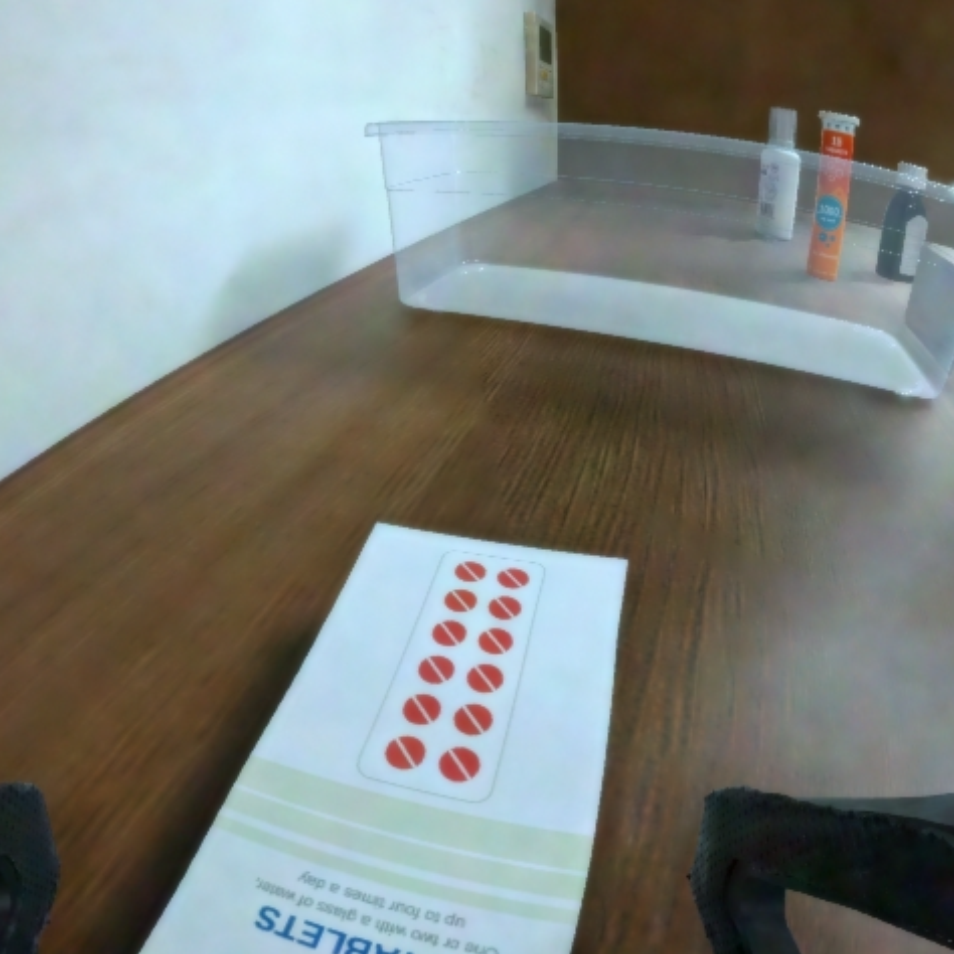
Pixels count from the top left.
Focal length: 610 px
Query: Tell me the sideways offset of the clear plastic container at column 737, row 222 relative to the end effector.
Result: right: 145 mm
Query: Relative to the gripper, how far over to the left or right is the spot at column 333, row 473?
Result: left: 17 mm
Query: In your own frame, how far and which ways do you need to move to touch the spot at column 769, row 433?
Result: right: 138 mm, up: 67 mm and forward: 127 mm
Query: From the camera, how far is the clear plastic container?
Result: about 218 mm
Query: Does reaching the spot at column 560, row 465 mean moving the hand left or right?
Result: right
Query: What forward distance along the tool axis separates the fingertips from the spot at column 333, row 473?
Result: about 118 mm
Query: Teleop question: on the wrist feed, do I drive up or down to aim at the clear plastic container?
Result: up
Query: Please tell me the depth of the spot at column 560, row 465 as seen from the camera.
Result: about 184 mm
